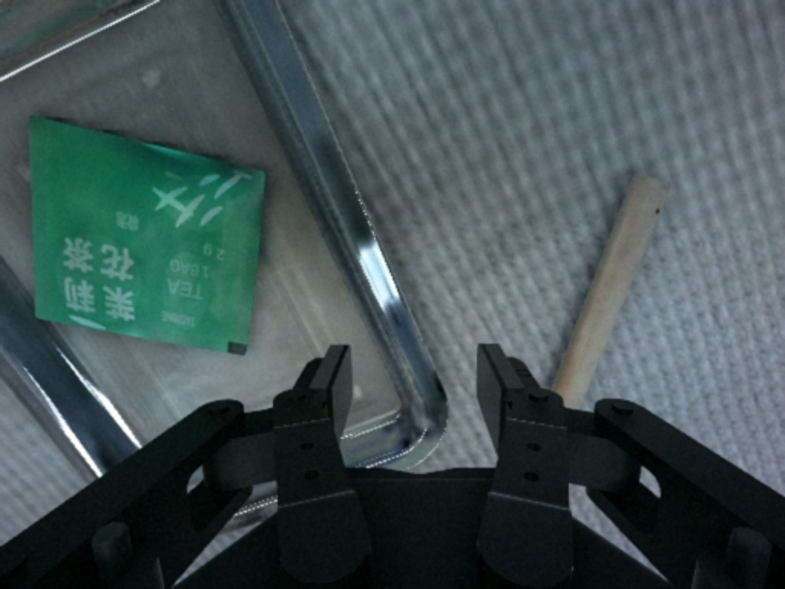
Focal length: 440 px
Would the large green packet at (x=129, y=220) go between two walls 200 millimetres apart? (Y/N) Y
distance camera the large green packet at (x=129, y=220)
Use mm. 191 millimetres
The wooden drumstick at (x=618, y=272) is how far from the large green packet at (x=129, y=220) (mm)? 217 millimetres
